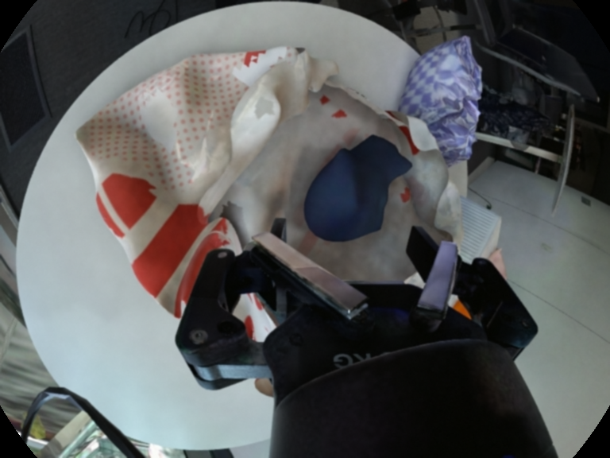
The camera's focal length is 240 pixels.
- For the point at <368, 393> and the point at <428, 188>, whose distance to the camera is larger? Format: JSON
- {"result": "point at <428, 188>"}
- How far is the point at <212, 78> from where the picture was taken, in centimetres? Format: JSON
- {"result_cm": 15.9}
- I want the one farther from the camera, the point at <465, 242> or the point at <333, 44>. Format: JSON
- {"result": "point at <465, 242>"}
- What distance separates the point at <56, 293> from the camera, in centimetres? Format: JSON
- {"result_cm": 15.1}
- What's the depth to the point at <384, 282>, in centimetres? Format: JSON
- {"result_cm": 10.0}
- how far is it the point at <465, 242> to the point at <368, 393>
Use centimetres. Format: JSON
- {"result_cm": 36.4}
